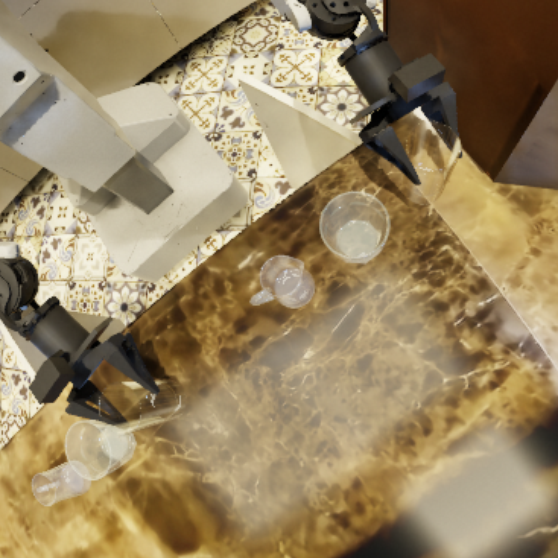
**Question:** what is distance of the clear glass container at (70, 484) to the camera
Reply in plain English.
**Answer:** The clear glass container at (70, 484) is at a depth of 55.7 centimeters.

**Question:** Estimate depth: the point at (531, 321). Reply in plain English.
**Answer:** The point at (531, 321) appears at a camera distance of 50.8 centimeters.

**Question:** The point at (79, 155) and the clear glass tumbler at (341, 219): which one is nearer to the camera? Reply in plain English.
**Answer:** For the point at (79, 155) versus the clear glass tumbler at (341, 219), closer to the camera is the clear glass tumbler at (341, 219).

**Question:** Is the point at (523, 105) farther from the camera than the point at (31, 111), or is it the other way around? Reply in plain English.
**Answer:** Of the point at (523, 105) and the point at (31, 111), the one farther from the camera is the point at (31, 111).

